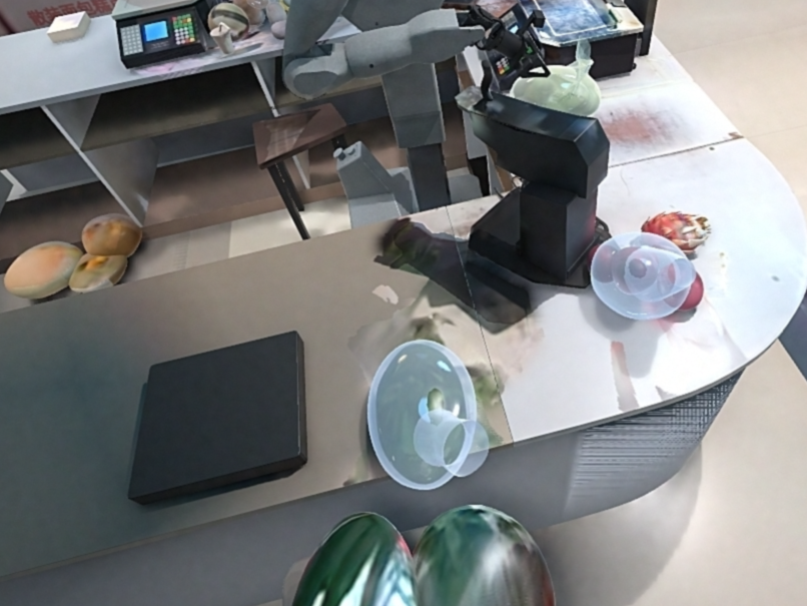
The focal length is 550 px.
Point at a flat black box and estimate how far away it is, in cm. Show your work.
Position in the image: (198, 434)
Opposite edges: (138, 437), (305, 396)
Apparent size = √((305 - 138)² + (437 - 396)²) = 172 px
Real size ≈ 32.8 cm
Depth = focal length · real size / apparent size = 550 · 32.8 / 172 = 104.9 cm
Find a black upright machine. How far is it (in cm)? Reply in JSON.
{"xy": [545, 225], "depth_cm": 112.2}
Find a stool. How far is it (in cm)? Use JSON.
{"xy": [314, 127], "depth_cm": 221.9}
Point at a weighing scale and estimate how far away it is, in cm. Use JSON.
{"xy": [584, 9], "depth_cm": 169.6}
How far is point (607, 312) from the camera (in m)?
1.178
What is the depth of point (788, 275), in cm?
118.2
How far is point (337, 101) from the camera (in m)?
2.956
